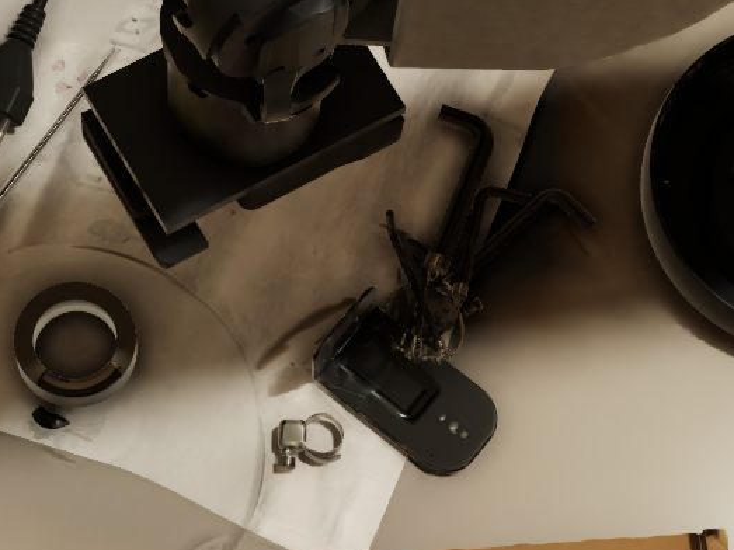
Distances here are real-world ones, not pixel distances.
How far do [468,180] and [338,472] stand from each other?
0.144m

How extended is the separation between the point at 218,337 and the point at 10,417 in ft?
0.316

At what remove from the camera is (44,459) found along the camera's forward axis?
1.167 m

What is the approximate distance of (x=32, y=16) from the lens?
122.3 cm

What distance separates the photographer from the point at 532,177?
48.22 inches

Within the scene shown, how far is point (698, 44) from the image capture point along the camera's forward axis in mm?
1252

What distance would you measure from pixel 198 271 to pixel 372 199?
8.4 centimetres

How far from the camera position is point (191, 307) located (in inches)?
46.99

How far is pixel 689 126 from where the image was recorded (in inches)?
48.61

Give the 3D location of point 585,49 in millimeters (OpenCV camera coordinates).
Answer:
(75, -77, 935)

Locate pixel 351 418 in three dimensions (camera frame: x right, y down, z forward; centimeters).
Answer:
(-0.7, 6.2, 118.1)

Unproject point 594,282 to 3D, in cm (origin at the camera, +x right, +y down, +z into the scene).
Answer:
(10.0, 0.3, 121.0)

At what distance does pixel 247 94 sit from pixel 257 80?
0.034m

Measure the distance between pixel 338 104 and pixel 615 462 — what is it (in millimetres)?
246

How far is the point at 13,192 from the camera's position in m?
1.206

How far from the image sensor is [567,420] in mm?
1188

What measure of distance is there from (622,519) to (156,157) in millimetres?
290

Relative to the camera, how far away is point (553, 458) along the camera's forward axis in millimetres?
1181
